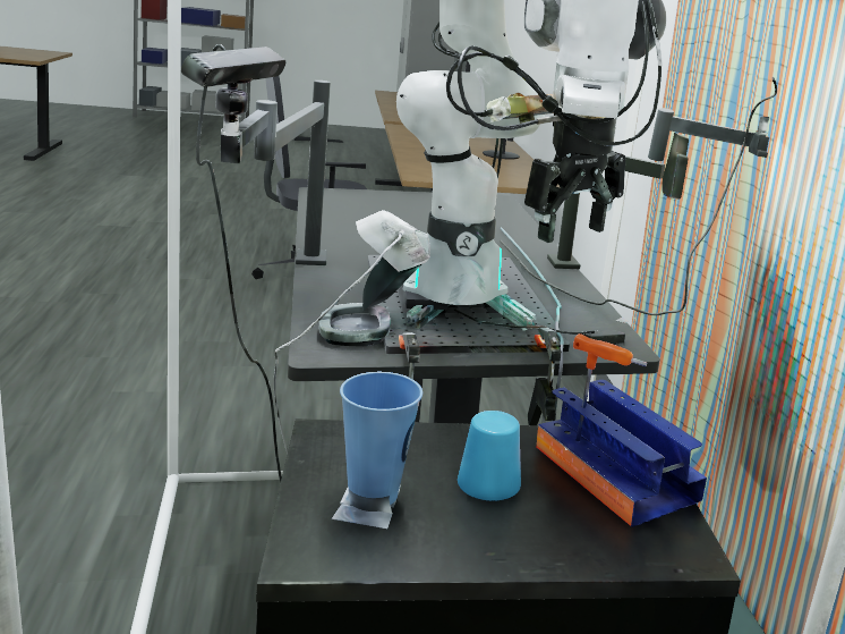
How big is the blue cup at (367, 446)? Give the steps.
Physical span ≈ 13.6 cm
Opposite edges: (356, 494), (386, 372)
Span in pixels = √((386 - 356)² + (494 - 372)²) = 126 px
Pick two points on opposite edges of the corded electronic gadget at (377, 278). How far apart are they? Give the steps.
Physical span ≈ 21.4 cm
Opposite edges: (353, 345), (400, 219)
Span in pixels = √((400 - 353)² + (345 - 219)²) = 134 px
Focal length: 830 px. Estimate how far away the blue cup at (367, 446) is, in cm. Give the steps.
Depth = focal length × physical span / span in pixels = 830 × 13.6 / 126 = 89.6 cm
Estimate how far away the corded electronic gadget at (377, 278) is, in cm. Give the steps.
Depth = focal length × physical span / span in pixels = 830 × 21.4 / 134 = 132.6 cm
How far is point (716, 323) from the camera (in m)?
2.281
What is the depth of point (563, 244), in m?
1.819
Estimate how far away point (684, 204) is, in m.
2.527
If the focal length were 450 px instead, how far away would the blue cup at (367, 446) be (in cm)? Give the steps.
Depth = focal length × physical span / span in pixels = 450 × 13.6 / 126 = 48.6 cm
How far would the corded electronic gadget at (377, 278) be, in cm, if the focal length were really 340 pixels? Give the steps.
Depth = focal length × physical span / span in pixels = 340 × 21.4 / 134 = 54.3 cm
